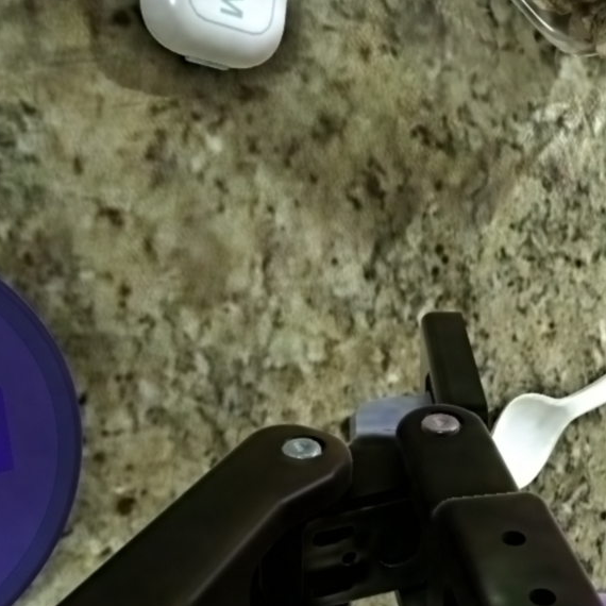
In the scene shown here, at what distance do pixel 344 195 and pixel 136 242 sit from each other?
8.0 cm

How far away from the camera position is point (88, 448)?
29.7cm

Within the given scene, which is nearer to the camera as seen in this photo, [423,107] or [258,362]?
[258,362]

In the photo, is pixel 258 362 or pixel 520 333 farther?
pixel 520 333

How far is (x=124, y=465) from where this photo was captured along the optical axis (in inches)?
11.94

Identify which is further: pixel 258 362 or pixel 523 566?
pixel 258 362

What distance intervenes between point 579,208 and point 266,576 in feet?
1.060

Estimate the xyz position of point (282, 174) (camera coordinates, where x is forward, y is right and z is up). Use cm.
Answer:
(32.9, -0.6, 4.2)

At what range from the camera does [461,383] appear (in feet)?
0.455

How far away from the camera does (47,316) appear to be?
0.288 metres

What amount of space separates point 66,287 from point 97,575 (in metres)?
0.201

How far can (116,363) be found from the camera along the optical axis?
30.0 centimetres

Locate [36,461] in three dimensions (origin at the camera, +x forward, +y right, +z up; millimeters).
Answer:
(265, -71, -43)

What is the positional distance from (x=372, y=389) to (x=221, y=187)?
3.68 inches

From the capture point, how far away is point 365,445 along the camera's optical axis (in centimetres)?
13.0

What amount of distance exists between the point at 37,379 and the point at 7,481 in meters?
0.028

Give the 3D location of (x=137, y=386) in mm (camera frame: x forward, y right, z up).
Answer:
(304, -50, -26)

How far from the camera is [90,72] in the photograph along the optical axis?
29.2 centimetres

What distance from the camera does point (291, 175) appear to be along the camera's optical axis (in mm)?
331

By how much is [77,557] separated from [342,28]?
0.194m

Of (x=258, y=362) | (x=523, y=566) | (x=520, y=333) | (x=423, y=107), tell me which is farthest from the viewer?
(x=520, y=333)

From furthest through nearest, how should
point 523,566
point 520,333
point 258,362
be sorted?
1. point 520,333
2. point 258,362
3. point 523,566

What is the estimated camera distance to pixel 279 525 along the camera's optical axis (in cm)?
10.9
